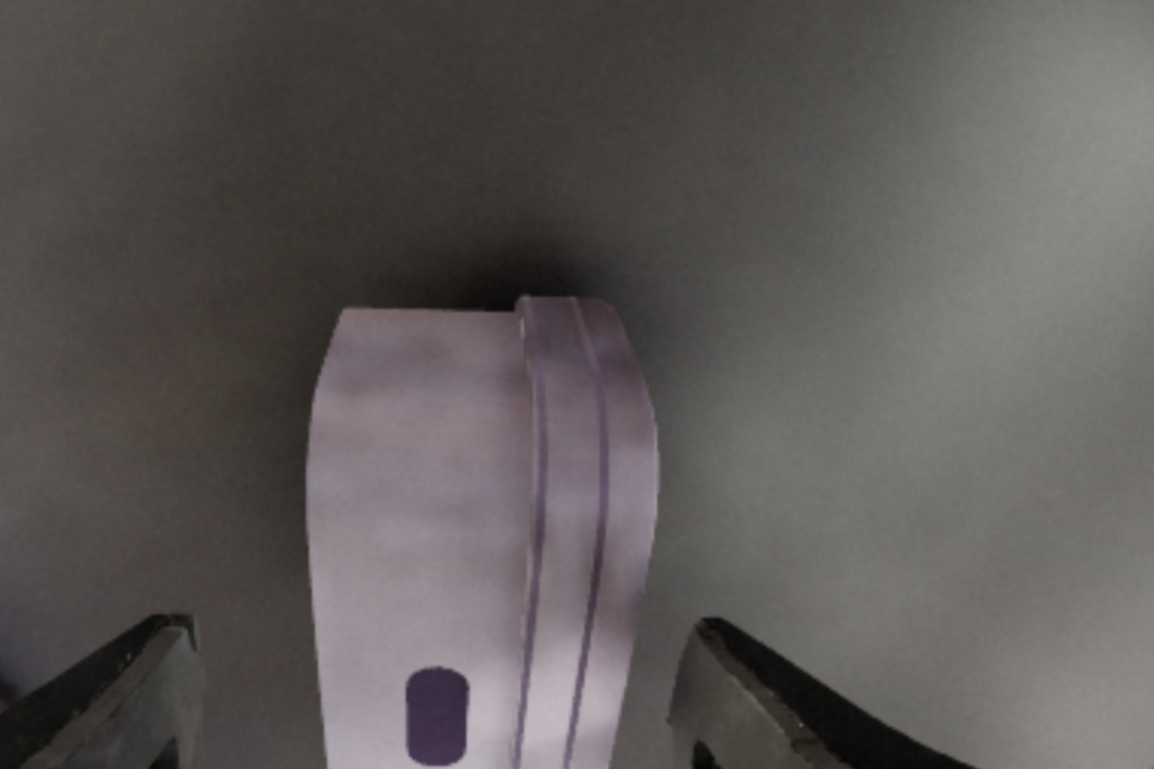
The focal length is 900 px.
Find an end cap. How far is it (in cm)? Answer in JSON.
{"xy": [513, 685], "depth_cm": 8.8}
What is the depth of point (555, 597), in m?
0.081
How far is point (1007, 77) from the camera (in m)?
0.087
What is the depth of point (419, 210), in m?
0.119
